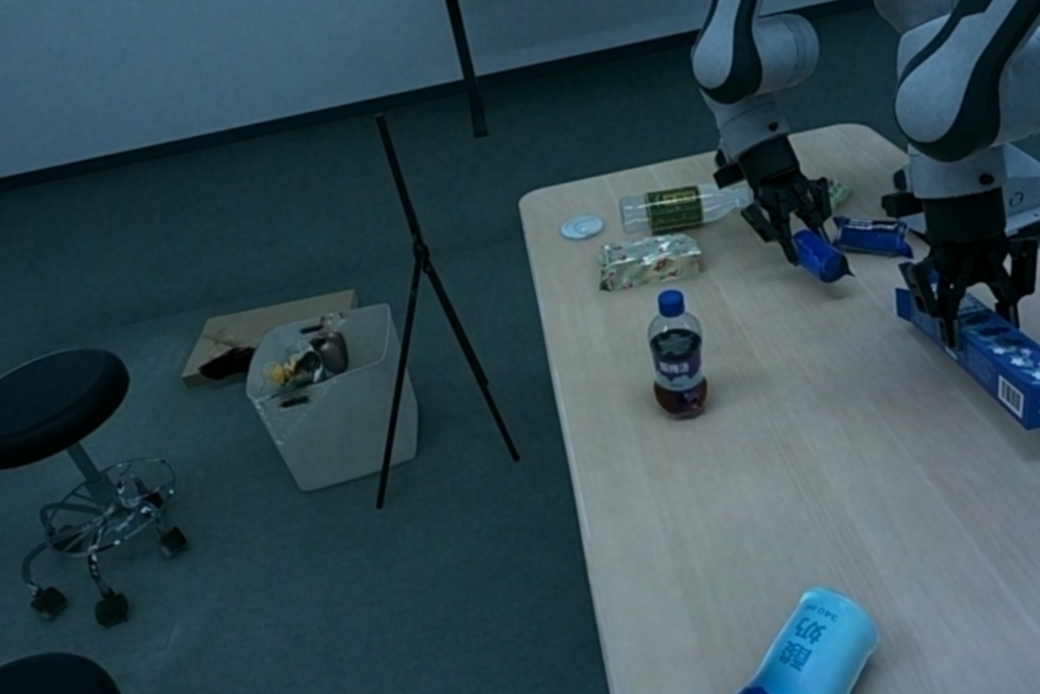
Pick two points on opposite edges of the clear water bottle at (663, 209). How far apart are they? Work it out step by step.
Real size ≈ 19.7 cm
Endpoints: (620, 216), (738, 197)
Apparent size = √((738 − 620)² + (216 − 197)²) = 120 px
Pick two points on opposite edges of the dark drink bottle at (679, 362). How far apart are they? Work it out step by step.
Real size ≈ 5.4 cm
Endpoints: (654, 366), (701, 360)
Apparent size = √((701 − 654)² + (366 − 360)²) = 47 px
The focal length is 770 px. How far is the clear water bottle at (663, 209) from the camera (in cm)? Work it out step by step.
Distance = focal length × real size ÷ apparent size = 770 × 19.7 ÷ 120 = 126.4 cm
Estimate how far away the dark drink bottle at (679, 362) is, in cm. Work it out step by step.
Distance = focal length × real size ÷ apparent size = 770 × 5.4 ÷ 47 = 88.5 cm
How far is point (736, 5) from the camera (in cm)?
92.4
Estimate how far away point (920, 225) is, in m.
1.126
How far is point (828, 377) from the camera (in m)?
0.927
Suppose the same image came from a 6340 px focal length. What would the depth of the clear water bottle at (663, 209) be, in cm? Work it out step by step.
Distance = focal length × real size ÷ apparent size = 6340 × 19.7 ÷ 120 = 1040.8 cm
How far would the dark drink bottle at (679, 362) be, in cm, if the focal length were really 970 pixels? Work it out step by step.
Distance = focal length × real size ÷ apparent size = 970 × 5.4 ÷ 47 = 111.4 cm
